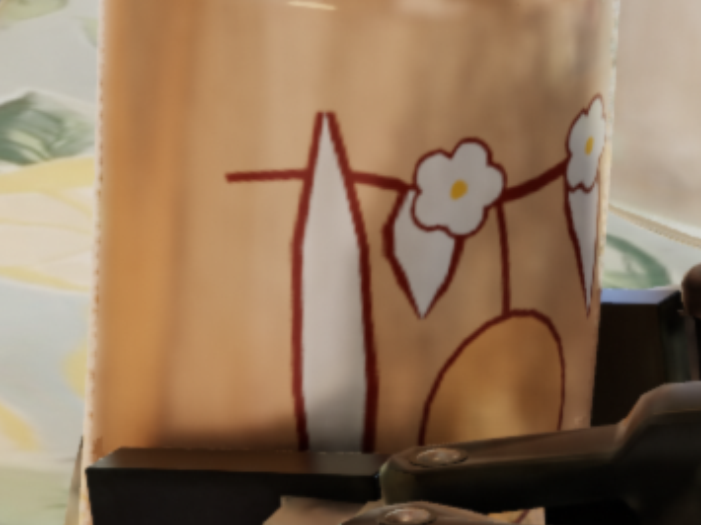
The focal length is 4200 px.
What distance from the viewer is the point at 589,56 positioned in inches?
17.59

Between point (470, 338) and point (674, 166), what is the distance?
269 mm

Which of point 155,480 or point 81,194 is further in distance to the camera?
point 81,194

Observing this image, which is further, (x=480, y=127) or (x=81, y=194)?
(x=81, y=194)

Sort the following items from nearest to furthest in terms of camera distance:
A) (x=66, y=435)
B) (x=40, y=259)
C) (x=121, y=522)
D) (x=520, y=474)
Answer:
(x=520, y=474) → (x=121, y=522) → (x=66, y=435) → (x=40, y=259)

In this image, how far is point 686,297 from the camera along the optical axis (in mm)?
484

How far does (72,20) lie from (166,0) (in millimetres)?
475

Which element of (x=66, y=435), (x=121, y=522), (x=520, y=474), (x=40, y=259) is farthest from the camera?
(x=40, y=259)

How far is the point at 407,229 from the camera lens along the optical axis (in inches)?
17.25

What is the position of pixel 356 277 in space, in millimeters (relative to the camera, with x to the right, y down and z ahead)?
(1, 2, 439)

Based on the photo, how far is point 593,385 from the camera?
473mm

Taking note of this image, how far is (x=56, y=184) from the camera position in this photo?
809mm

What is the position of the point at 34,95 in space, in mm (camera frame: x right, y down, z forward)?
(-65, -34, 861)

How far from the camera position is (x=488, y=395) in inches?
17.70

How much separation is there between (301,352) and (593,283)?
0.127 ft

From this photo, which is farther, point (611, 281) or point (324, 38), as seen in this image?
point (611, 281)

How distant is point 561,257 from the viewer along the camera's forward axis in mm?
452

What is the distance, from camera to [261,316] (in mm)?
442

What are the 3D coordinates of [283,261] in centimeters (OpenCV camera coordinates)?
(-0.7, 0.0, 43.9)

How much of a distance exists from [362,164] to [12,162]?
390mm

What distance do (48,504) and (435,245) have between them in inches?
9.31

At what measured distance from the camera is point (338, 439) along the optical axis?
0.445 m

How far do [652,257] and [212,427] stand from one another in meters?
0.348
